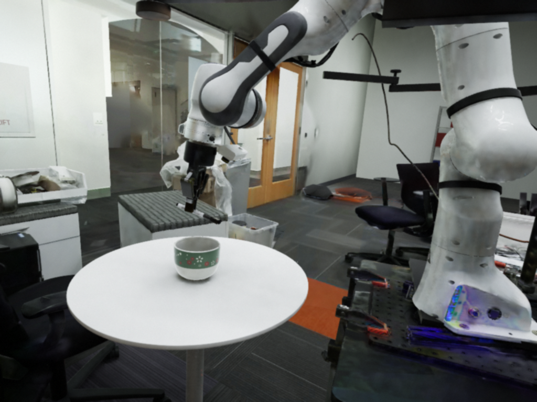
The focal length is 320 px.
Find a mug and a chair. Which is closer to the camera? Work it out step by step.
Mug: at (192, 255), depth ~ 78.2 cm
Chair: at (426, 204), depth ~ 229.3 cm
Comparison: 78.2 < 229.3
Closer: mug
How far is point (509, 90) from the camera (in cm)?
52.2
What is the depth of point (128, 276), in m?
0.827
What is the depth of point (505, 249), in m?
1.623
